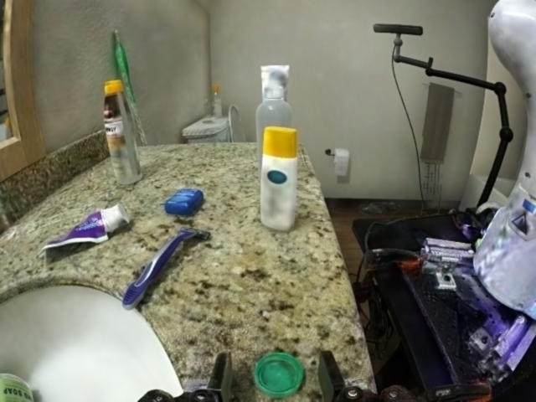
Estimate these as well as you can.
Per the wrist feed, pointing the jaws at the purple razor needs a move up.
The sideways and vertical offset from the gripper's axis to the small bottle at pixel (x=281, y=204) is 11 millimetres right and 92 millimetres up.
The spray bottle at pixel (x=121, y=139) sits 411 millimetres from the gripper's fingertips.
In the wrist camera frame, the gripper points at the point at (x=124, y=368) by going down.
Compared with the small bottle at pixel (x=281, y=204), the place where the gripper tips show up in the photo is lower.
